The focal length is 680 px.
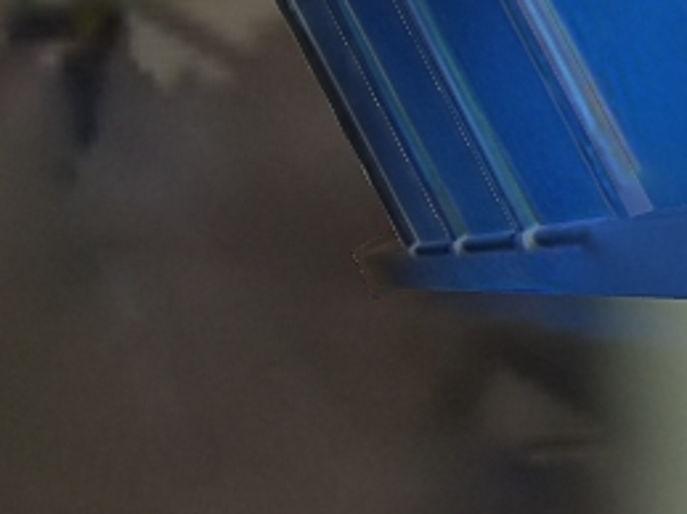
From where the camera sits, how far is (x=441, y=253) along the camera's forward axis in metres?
0.736

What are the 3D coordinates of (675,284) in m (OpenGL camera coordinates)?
(0.180, -0.016, -0.454)

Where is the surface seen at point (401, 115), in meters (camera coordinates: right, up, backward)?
(0.045, 0.137, -0.692)

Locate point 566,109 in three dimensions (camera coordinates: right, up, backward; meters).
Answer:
(0.126, 0.090, -0.467)

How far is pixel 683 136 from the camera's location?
41.5 cm

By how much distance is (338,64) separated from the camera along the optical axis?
2.531 feet

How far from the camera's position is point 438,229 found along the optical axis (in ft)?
2.479

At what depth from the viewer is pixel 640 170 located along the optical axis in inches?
17.92

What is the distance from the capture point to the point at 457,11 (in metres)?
0.530

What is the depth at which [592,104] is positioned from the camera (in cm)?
45.7

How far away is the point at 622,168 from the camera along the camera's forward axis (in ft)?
1.515

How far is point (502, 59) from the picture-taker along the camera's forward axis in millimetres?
514
